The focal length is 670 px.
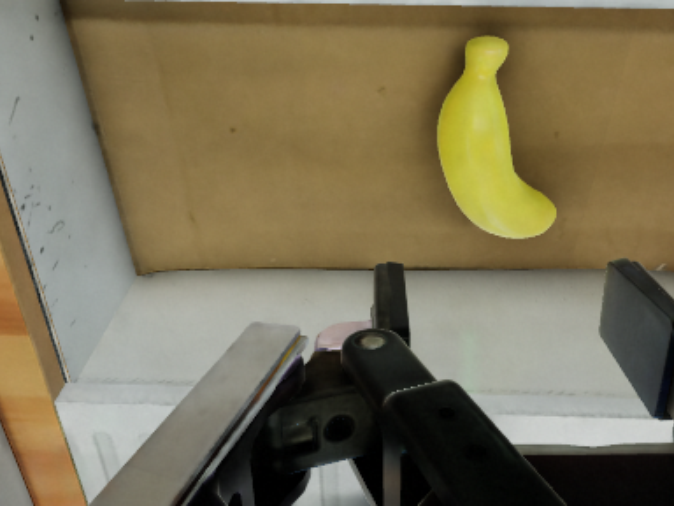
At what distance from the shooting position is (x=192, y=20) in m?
0.26

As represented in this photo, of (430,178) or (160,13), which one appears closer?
(160,13)

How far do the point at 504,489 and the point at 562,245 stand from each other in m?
0.27

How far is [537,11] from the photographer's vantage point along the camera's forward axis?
253mm

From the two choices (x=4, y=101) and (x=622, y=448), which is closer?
(x=622, y=448)

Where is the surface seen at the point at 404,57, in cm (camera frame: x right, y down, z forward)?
(2.7, -7.8, 26.8)

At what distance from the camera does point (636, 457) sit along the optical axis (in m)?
0.10

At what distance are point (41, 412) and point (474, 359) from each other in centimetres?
17.6

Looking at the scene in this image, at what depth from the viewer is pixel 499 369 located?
279 millimetres

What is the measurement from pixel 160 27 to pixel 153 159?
2.44 inches

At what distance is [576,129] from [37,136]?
0.21 metres

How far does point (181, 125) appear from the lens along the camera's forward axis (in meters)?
0.29

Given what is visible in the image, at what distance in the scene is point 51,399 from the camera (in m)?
0.27

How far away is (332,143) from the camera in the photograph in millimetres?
297

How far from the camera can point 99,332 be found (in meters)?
0.30

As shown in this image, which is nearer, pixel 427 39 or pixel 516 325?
pixel 427 39

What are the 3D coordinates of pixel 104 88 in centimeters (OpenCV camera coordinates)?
(-9.6, -6.8, 28.4)
